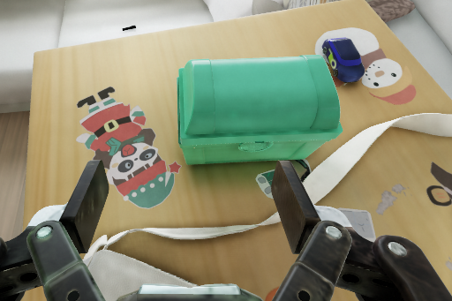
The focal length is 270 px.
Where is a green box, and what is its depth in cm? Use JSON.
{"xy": [232, 110], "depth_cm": 20.6}
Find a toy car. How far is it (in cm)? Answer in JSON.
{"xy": [352, 70], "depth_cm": 32.7}
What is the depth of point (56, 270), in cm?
8.0
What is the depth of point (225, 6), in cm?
118.2
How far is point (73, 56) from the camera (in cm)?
36.2
